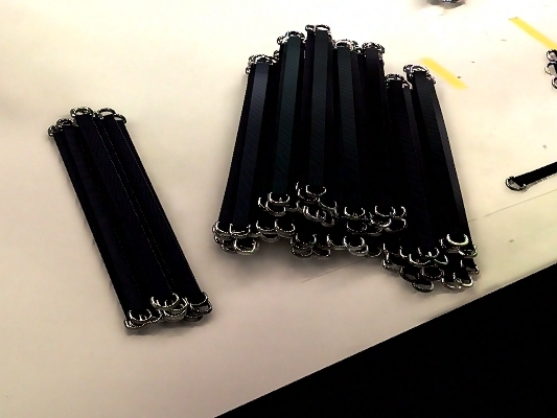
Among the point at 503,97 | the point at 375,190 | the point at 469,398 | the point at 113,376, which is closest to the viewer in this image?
the point at 113,376

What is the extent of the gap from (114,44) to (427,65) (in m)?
0.411

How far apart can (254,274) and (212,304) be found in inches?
2.81

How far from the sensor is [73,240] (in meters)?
1.817

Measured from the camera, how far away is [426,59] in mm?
2204

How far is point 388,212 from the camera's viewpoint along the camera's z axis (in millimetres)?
1875

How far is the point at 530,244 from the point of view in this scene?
1.904m

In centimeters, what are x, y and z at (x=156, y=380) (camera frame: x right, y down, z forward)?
(-12.1, 17.1, 165.6)

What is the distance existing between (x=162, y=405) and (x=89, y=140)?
42.4cm

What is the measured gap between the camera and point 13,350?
1.668 m

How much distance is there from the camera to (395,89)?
2081 millimetres

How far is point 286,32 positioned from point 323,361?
1.834 ft

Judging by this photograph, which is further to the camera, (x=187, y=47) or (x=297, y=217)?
(x=187, y=47)

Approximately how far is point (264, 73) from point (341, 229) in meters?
0.292

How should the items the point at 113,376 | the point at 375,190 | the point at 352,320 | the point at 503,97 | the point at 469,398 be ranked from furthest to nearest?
the point at 469,398, the point at 503,97, the point at 375,190, the point at 352,320, the point at 113,376

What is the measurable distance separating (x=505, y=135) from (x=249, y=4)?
41.7 centimetres

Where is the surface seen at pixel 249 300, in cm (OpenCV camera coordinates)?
(-3.1, 9.7, 177.0)

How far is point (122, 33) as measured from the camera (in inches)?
85.42

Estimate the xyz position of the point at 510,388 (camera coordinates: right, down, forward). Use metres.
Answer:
(0.392, 0.303, 2.812)

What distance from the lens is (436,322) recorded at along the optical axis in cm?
178.8

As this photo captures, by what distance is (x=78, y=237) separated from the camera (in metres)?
1.823

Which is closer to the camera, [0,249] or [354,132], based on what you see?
[0,249]

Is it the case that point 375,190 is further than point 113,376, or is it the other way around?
point 375,190
